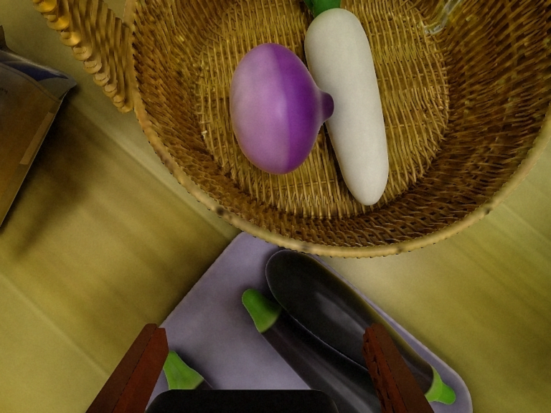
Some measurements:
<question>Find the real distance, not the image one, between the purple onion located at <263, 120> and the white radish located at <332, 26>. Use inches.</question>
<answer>~3.6 in</answer>
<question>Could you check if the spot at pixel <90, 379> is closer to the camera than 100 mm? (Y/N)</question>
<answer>N</answer>
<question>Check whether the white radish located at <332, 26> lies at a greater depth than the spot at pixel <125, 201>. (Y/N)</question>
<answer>N</answer>
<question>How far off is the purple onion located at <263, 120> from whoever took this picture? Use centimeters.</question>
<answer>~15.2 cm</answer>
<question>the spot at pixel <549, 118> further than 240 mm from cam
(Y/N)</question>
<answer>N</answer>
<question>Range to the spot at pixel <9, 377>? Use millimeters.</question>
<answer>~223 mm</answer>
